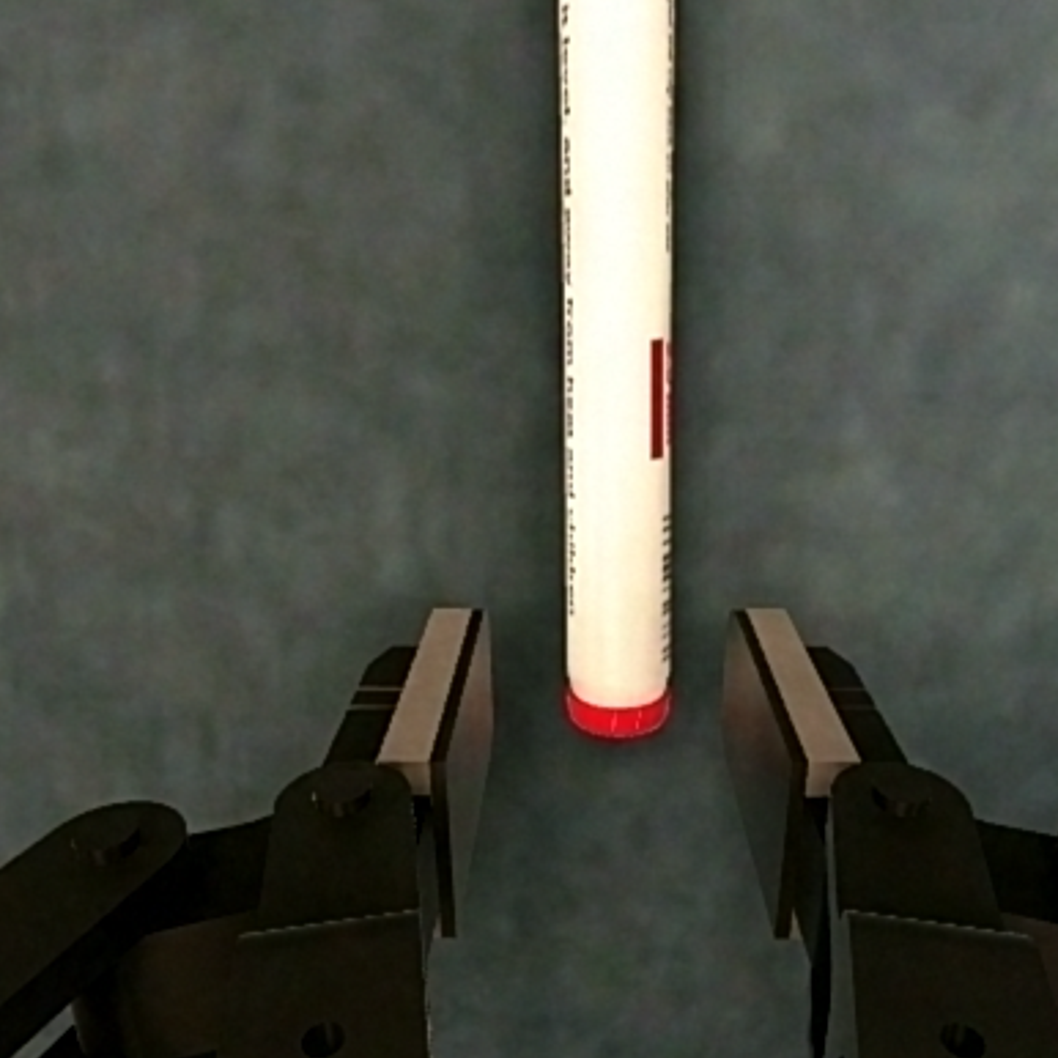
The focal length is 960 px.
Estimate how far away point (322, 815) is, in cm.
8.3
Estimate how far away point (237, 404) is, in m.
0.144
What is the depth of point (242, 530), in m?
0.149
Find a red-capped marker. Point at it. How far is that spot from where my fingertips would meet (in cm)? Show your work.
Where the fingertips would meet: at (609, 697), depth: about 12.5 cm
Red-capped marker: at (607, 86), depth: about 11.8 cm
Ahead = object depth - fingertip depth = 11.8 - 12.5 = -0.7 cm
Right of the fingertips: about 0.0 cm
Down from the fingertips: about -7.6 cm
Distance = sqrt(ahead^2 + right^2 + down^2) = sqrt((-0.7)^2 + 0.0^2 + (-7.6)^2) = 7.6 cm
